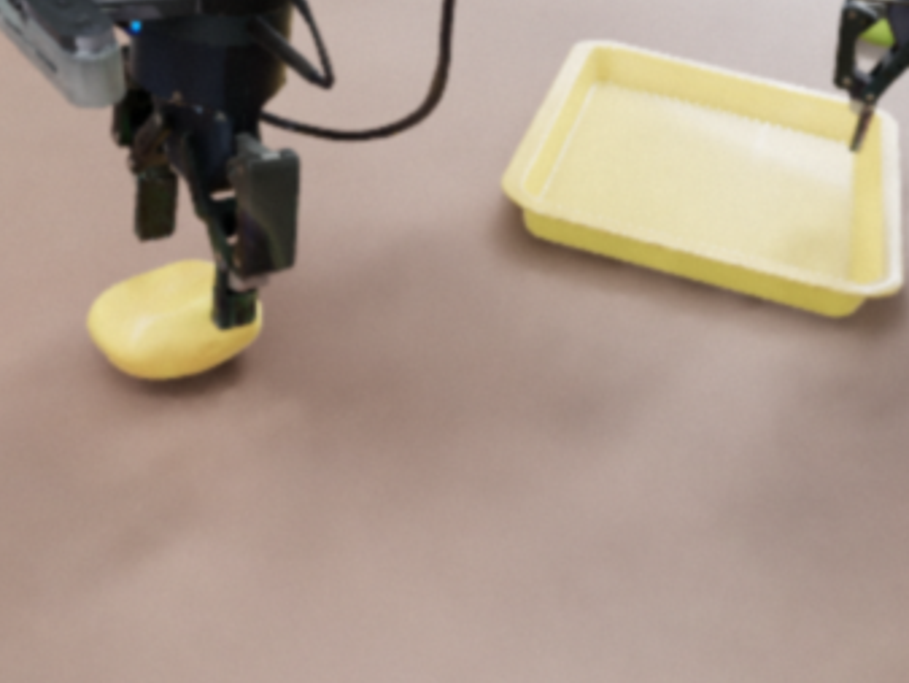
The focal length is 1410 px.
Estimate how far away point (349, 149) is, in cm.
101.0
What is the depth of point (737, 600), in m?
0.673
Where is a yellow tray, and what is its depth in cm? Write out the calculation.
Position in the image: (778, 203)
Opposite edges: (528, 129), (900, 222)
Apparent size = √((900 - 528)² + (222 - 129)²) = 383 px
True size ≈ 26.4 cm
Depth = focal length · true size / apparent size = 1410 · 26.4 / 383 = 97.2 cm
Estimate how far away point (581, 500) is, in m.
0.718
